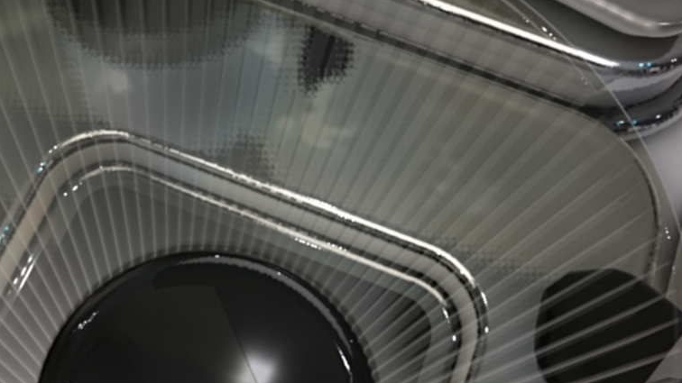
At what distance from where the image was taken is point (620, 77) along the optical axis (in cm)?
20.3

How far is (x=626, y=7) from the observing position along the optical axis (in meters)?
0.19

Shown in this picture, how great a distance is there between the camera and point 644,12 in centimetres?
19.4

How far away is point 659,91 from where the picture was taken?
217 mm

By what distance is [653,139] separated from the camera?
0.22m

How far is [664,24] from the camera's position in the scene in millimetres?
193

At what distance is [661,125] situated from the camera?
0.22m

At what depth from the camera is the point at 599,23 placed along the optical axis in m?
0.20
